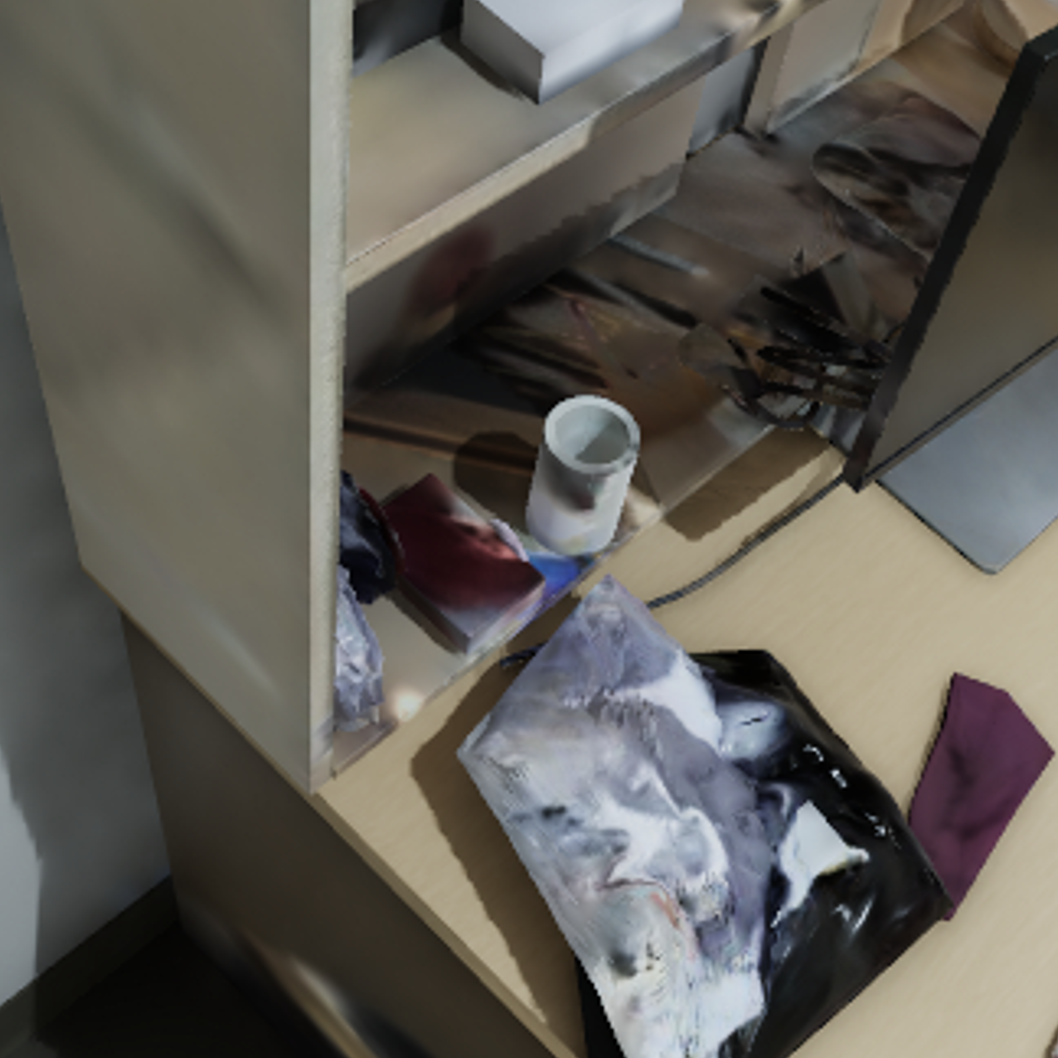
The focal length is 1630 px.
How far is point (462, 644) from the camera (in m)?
1.11
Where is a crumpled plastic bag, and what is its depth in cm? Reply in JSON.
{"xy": [811, 785], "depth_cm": 109.4}
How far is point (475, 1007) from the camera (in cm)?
114.2
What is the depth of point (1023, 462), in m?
1.32
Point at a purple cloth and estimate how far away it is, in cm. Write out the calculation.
Position in the image: (977, 752)
Edges: (917, 785), (1011, 816)
Size in the image = √((1011 - 917)² + (816 - 785)²) = 99 px
Physical size ≈ 7.0 cm
Depth = focal length × physical size / size in the image = 1630 × 7.0 / 99 = 115.3 cm
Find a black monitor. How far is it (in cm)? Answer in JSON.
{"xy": [1000, 462], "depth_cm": 131.2}
